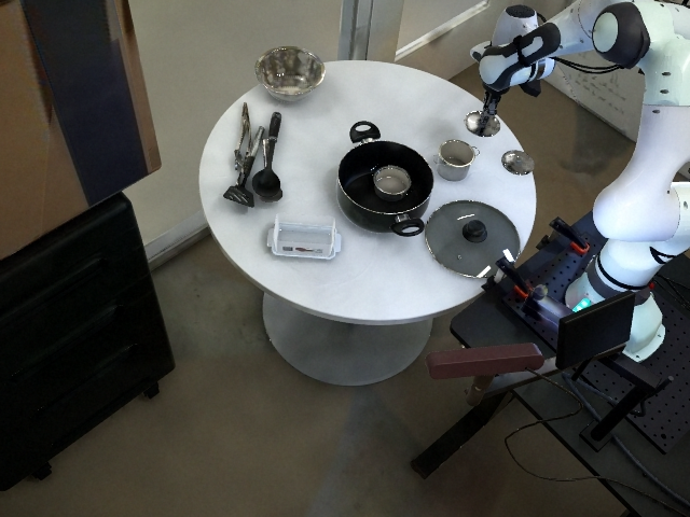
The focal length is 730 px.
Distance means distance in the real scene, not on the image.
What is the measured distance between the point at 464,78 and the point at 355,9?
982 mm

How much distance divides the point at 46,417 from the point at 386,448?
1006 millimetres

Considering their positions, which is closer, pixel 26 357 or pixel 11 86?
pixel 11 86

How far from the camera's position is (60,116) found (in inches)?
53.20

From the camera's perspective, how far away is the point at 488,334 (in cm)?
159.6

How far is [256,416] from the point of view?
7.598 ft

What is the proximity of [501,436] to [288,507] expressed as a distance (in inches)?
28.18

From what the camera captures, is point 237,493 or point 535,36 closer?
point 535,36

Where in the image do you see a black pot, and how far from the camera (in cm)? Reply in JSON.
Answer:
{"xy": [352, 201], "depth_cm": 176.8}

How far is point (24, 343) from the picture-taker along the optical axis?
5.463 ft

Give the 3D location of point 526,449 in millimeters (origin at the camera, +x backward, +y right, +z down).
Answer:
(-2316, 580, 611)

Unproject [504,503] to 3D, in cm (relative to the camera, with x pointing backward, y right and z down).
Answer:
(-221.5, 48.6, 74.9)

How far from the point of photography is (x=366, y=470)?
7.360 feet

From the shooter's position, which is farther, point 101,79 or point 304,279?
point 304,279

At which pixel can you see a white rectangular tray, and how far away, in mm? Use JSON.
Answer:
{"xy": [336, 246], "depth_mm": 1791}

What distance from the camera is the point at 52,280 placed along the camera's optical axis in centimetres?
159.0

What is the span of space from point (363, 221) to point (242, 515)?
38.76 inches

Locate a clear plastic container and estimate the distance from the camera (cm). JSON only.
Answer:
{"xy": [314, 235], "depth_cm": 181.8}

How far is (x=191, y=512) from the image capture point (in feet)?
7.012

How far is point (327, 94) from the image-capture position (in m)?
2.120
